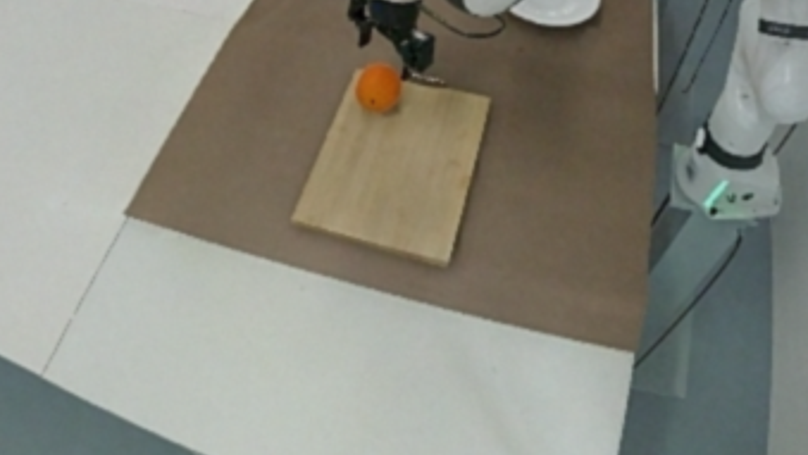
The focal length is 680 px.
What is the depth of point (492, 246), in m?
0.974
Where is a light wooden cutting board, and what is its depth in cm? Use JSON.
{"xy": [415, 151], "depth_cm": 106.5}
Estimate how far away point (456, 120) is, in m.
1.104
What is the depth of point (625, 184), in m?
1.041
